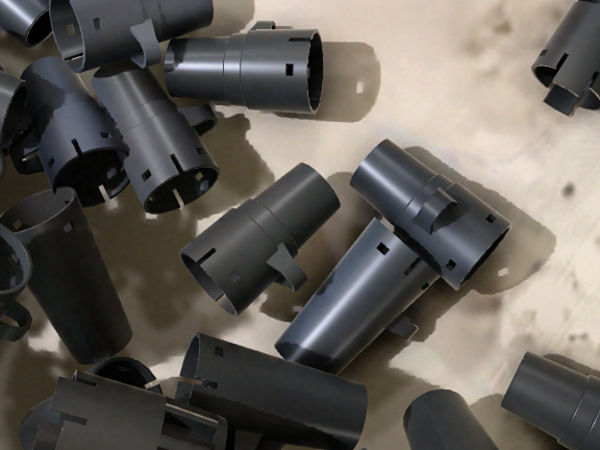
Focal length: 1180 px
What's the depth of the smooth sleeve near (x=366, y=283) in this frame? 13.1 inches.
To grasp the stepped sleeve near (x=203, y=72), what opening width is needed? 0.9 inches.
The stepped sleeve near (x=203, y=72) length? 1.9 inches.
